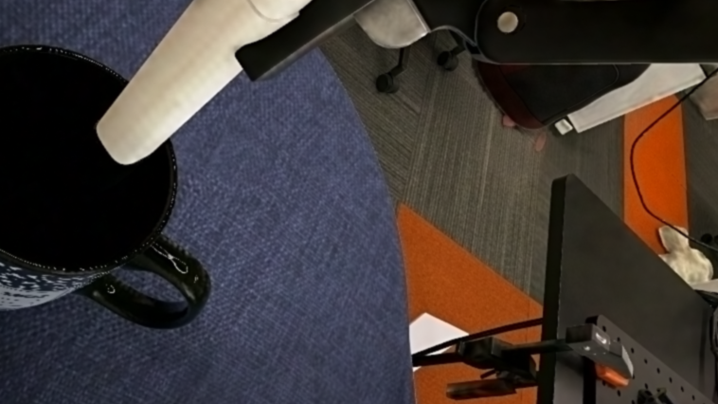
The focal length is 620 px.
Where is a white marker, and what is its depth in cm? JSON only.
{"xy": [219, 19], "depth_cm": 13.0}
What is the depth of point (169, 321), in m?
0.29
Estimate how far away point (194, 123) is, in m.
0.45
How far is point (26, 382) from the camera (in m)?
0.34
